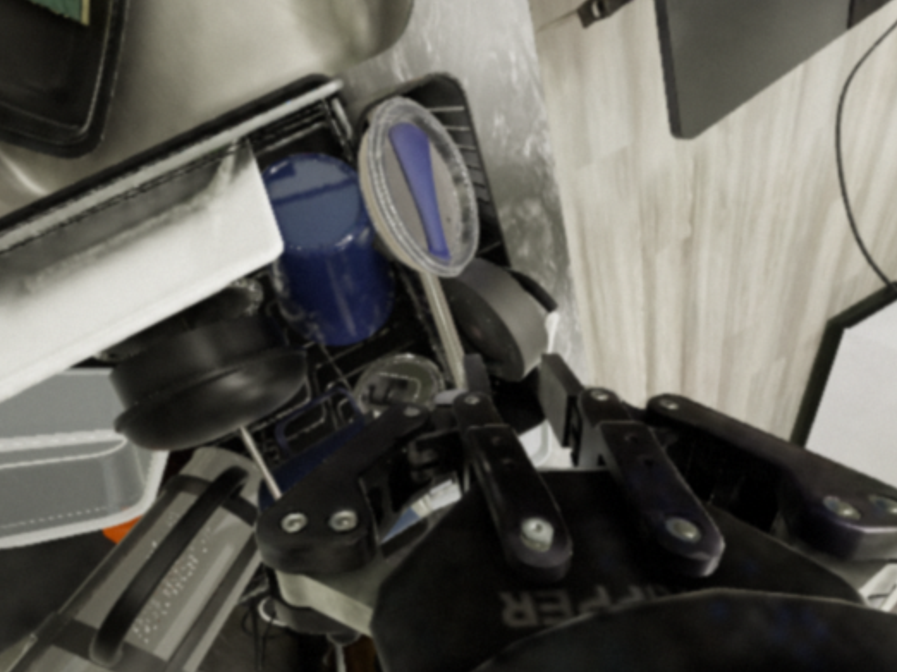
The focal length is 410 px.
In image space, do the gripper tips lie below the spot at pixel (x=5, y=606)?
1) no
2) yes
1) no

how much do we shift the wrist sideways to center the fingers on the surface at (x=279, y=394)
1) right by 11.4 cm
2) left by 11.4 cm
2) left by 11.4 cm

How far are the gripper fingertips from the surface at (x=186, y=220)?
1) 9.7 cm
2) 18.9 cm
2) 18.9 cm

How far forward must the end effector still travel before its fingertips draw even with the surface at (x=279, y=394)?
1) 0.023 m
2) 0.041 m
2) 0.041 m

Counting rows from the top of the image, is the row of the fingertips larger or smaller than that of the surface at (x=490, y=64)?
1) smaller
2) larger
2) larger

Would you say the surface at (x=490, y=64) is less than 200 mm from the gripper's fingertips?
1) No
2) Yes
1) No

